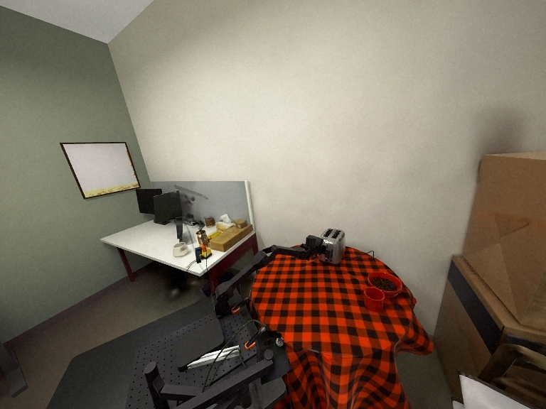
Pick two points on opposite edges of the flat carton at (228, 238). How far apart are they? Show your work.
True size: about 46.5 cm
Opposite edges: (212, 249), (251, 225)
Apparent size = sqrt((251 - 212)^2 + (249 - 225)^2) = 46 px
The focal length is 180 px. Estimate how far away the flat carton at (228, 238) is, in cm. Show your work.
Depth = focal length * true size / apparent size = 180 * 46.5 / 46 = 182.0 cm
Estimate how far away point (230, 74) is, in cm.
158.6
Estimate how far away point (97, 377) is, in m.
0.710
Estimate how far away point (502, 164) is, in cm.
86.3
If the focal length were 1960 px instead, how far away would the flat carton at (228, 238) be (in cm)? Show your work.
Depth = focal length * true size / apparent size = 1960 * 46.5 / 46 = 1981.3 cm
